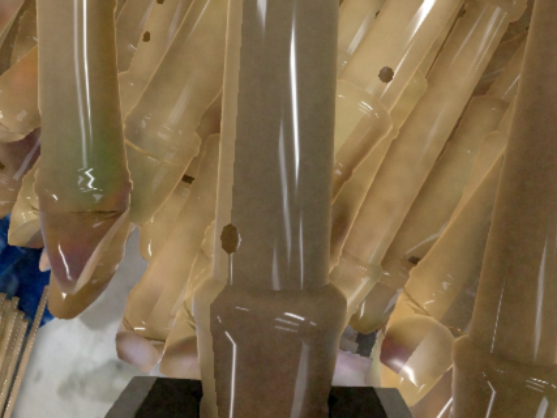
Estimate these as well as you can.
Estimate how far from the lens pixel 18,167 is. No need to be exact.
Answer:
Roughly 27 cm.
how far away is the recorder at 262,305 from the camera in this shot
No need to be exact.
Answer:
Roughly 7 cm.
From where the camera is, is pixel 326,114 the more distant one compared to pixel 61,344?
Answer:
No.
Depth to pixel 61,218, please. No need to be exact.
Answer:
Roughly 13 cm.
